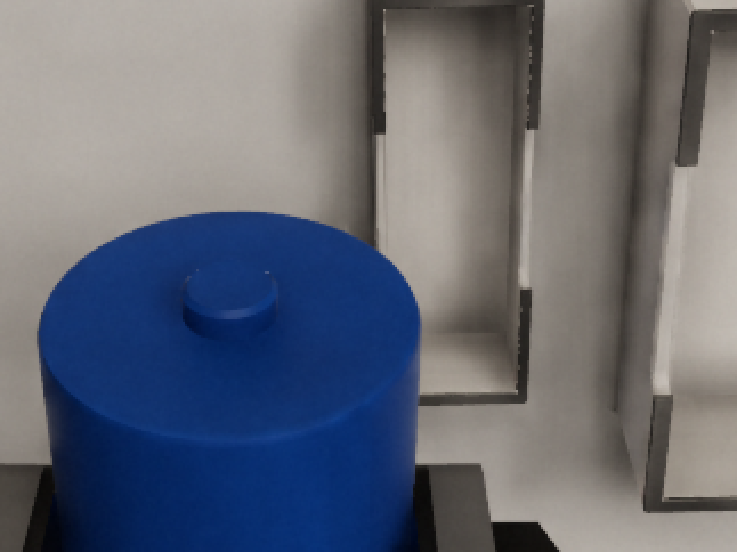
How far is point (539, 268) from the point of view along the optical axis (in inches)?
7.39

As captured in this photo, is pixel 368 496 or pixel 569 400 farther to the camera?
pixel 569 400

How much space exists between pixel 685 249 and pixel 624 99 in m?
0.023

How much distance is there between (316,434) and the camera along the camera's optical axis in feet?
0.387

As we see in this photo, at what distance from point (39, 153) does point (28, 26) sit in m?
0.017

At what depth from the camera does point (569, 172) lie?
18.0cm

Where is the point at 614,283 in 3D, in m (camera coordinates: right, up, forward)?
(0.031, -0.001, 0.189)

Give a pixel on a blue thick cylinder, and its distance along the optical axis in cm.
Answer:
(172, 491), 11.9 cm

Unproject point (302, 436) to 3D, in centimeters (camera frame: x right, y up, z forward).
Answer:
(-0.5, -1.3, 11.7)

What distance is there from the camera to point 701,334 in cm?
19.4

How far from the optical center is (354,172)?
0.589 ft

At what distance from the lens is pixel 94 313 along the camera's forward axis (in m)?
0.129

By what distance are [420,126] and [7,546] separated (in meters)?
0.072

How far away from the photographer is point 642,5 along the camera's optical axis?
16.8cm

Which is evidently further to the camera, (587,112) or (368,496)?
(587,112)

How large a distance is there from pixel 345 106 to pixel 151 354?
0.193 feet

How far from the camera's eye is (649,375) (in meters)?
0.177
